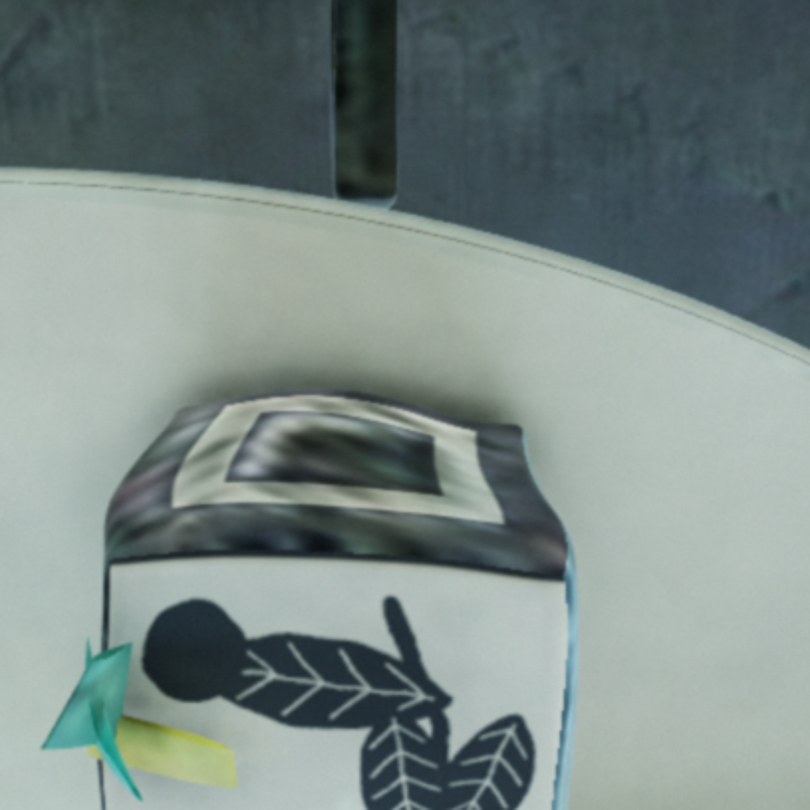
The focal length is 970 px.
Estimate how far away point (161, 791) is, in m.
0.161
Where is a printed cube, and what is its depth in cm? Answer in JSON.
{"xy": [348, 628], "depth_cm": 15.3}
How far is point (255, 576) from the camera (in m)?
0.150
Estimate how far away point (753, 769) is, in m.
0.259
